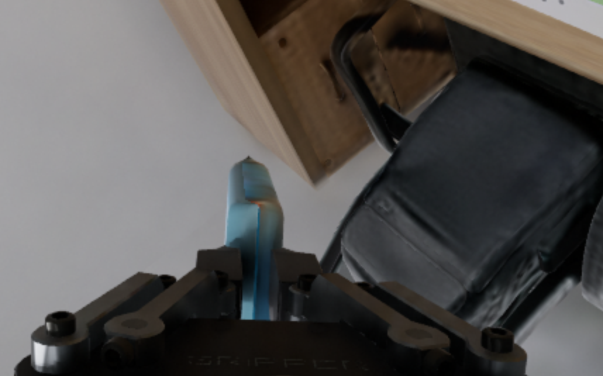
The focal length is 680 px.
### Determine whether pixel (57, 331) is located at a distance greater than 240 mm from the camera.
No

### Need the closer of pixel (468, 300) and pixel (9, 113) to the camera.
pixel (468, 300)

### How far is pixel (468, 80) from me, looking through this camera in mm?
1226

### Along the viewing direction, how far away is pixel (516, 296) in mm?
1144

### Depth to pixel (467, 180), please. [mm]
1149

